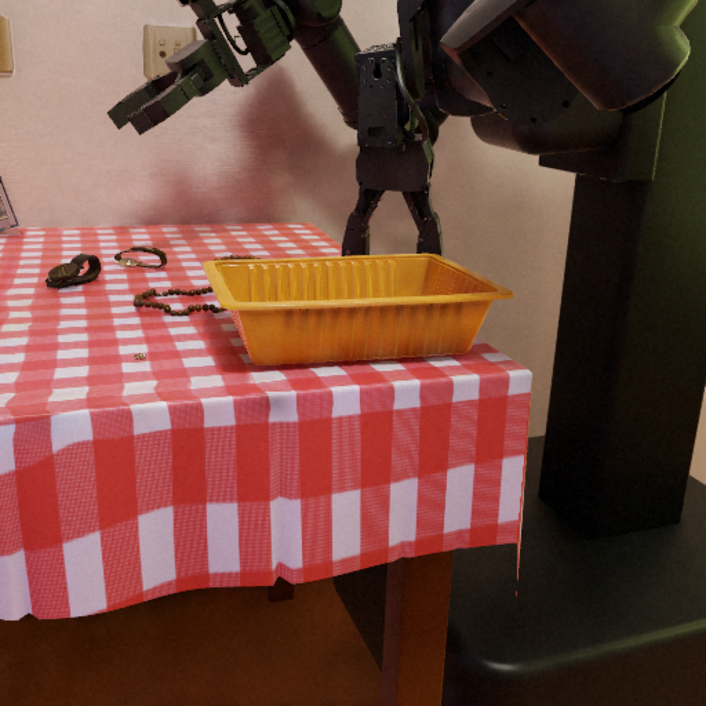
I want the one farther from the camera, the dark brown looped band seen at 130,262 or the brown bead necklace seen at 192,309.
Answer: The dark brown looped band.
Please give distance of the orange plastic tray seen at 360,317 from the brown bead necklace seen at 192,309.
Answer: 0.24 metres.
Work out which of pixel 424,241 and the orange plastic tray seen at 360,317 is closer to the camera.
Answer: The orange plastic tray seen at 360,317.
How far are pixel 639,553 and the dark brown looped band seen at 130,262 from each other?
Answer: 0.84 metres.
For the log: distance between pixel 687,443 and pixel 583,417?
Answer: 0.17 metres.
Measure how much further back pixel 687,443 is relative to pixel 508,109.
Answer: 0.57 metres.
